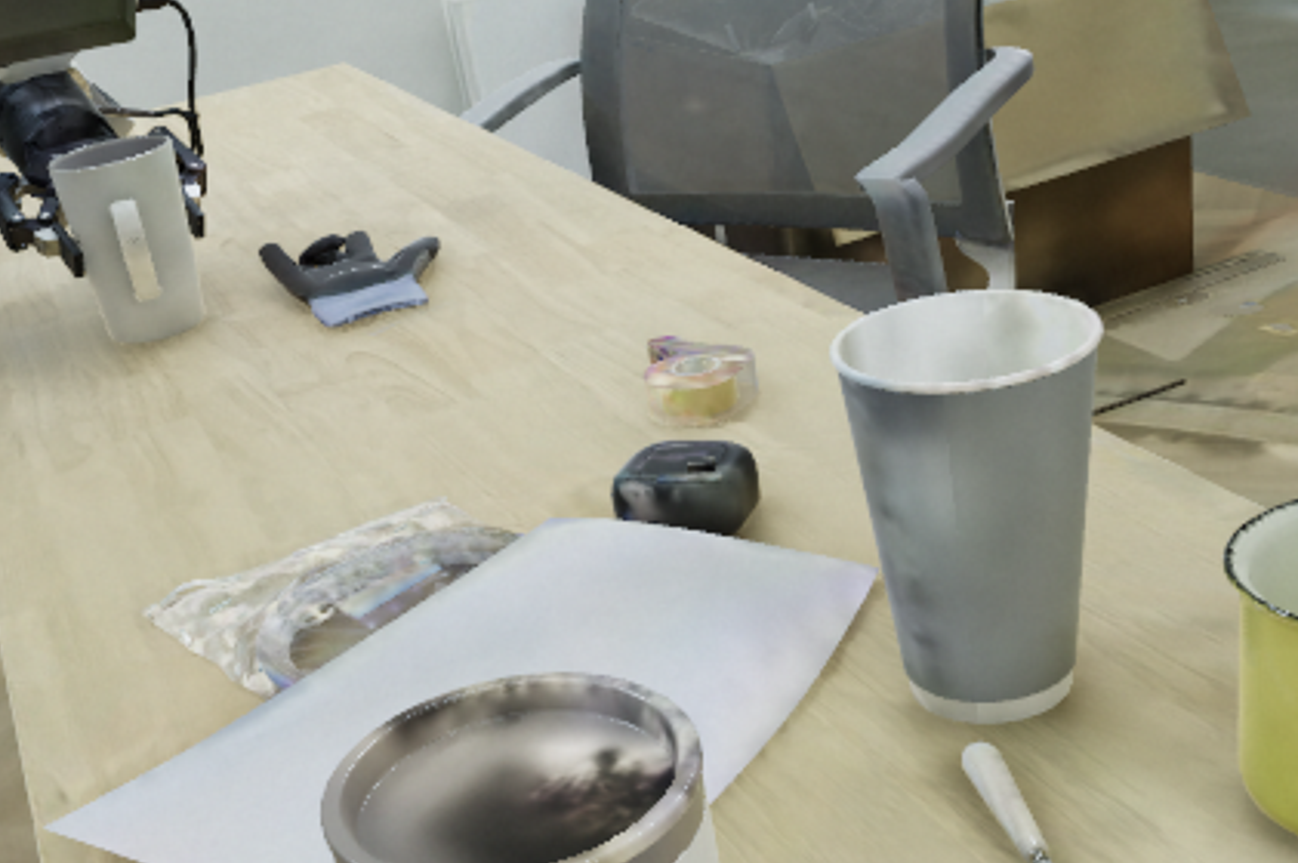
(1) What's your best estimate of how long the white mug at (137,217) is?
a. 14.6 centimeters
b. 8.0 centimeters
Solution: a.
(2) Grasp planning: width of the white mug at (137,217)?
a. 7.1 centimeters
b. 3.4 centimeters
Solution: a.
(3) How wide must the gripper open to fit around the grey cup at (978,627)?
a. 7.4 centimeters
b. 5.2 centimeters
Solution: a.
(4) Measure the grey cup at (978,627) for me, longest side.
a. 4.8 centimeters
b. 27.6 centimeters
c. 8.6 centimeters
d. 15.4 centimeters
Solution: d.
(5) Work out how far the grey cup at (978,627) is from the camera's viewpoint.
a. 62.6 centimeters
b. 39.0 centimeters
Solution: a.
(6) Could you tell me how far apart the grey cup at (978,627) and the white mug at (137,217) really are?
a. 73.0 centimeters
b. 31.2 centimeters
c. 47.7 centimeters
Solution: a.
